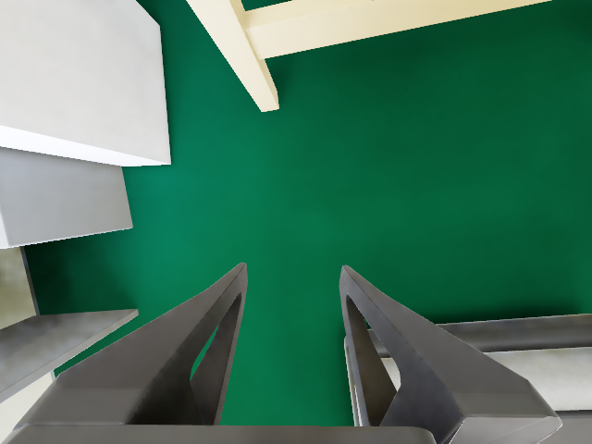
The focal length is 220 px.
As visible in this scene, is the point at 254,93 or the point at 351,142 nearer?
the point at 254,93

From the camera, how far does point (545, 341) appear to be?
368 mm

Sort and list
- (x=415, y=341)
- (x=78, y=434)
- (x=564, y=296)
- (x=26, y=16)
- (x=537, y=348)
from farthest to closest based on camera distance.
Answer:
1. (x=564, y=296)
2. (x=537, y=348)
3. (x=26, y=16)
4. (x=415, y=341)
5. (x=78, y=434)

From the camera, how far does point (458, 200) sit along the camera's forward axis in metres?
0.46

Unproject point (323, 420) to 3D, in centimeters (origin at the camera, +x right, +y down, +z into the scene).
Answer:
(6.8, 49.4, 54.8)

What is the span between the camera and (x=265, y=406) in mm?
562

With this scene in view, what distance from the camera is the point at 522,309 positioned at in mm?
470

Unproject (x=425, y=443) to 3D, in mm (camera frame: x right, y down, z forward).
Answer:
(21, 35, 35)

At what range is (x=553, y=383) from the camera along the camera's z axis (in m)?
0.30

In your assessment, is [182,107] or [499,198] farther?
[182,107]

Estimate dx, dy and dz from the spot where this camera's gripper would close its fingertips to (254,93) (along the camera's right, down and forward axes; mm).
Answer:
(-74, -261, 285)

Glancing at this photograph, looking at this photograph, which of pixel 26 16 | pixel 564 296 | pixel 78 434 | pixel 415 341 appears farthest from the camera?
pixel 564 296

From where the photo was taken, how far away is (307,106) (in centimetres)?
47.3

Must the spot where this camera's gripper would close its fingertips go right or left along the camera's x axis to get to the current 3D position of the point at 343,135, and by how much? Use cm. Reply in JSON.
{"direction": "right", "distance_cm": 10.3}

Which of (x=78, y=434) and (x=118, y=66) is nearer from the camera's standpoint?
(x=78, y=434)

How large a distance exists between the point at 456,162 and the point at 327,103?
0.29 meters

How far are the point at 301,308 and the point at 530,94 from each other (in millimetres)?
639

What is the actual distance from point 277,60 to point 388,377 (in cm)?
56.2

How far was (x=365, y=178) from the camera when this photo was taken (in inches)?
18.72

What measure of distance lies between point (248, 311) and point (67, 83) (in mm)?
513

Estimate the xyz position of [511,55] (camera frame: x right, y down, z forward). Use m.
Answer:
(0.414, -0.320, 0.422)

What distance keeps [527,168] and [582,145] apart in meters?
0.10

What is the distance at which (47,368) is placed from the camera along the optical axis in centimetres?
38.1

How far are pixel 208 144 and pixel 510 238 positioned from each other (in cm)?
68.0

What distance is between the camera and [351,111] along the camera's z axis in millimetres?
464

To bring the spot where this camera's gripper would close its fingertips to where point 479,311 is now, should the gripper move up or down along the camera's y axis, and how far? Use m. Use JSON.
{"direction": "down", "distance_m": 0.167}

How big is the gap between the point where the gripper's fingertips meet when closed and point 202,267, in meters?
0.49
